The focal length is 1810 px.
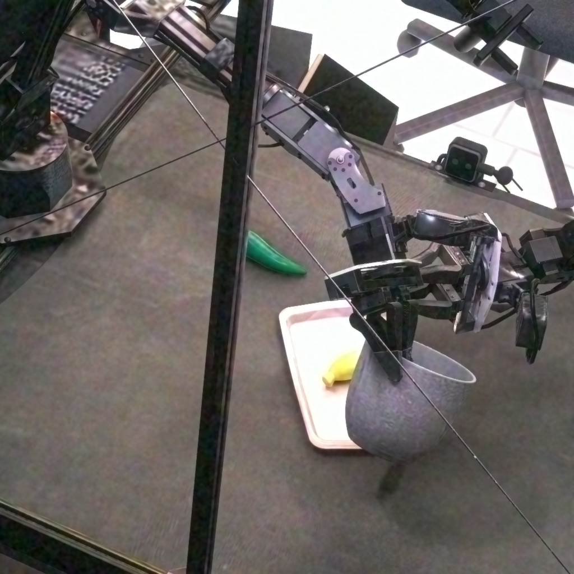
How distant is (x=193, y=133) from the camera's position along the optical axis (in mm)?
2357

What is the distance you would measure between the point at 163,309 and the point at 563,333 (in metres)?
0.478

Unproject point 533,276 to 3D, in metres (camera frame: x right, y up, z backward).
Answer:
(0.274, 0.012, -2.004)

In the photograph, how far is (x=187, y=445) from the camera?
1.995m

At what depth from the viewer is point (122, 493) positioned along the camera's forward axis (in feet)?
6.369

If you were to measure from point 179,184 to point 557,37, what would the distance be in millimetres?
1073

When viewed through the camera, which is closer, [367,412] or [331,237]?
[367,412]

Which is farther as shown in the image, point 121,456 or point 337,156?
point 121,456

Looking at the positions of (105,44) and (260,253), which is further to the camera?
(105,44)

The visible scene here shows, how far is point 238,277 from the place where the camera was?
1.510 metres

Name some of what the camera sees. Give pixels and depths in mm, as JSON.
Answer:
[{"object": "green chili pepper", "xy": [264, 253], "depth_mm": 2181}]

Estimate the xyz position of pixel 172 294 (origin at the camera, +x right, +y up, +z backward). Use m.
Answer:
(-0.136, -0.008, -2.153)

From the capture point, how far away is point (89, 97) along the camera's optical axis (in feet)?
7.835

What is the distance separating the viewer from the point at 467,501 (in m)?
1.974

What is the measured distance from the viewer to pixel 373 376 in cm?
186.1

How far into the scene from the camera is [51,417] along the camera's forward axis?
6.581 ft

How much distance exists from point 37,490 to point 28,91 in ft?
1.534

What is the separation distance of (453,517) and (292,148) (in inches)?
17.25
